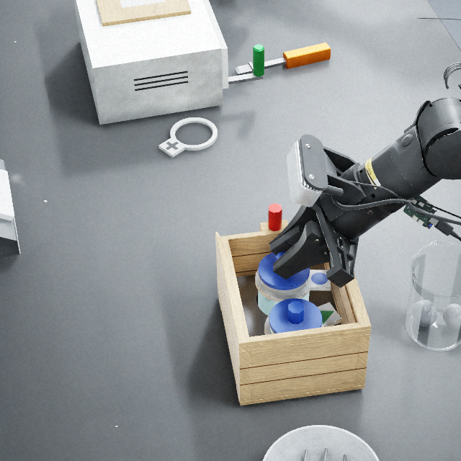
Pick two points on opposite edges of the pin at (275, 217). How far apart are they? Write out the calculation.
Physical span ≈ 3.1 cm
Endpoints: (275, 203), (275, 231)
Span in the image = 231 − 203 = 28 px
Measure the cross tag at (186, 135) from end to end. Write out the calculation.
Physical span ≈ 7.1 cm
Endpoints: (164, 142), (216, 127)
Span in the image = √((216 − 164)² + (142 − 127)²) = 54 px
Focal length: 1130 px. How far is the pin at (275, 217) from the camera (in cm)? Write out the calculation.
Distance from the camera = focal length × physical span ÷ span in the image = 1130 × 3.1 ÷ 28 = 125.1 cm
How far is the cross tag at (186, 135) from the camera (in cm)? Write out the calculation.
Distance from the camera = focal length × physical span ÷ span in the image = 1130 × 7.1 ÷ 54 = 148.6 cm
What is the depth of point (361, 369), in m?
1.14
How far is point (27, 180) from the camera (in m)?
1.40
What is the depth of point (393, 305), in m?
1.25
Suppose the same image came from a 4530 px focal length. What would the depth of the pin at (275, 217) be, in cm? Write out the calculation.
Distance from the camera = focal length × physical span ÷ span in the image = 4530 × 3.1 ÷ 28 = 501.5 cm
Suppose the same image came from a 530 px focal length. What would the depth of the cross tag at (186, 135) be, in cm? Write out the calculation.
Distance from the camera = focal length × physical span ÷ span in the image = 530 × 7.1 ÷ 54 = 69.7 cm
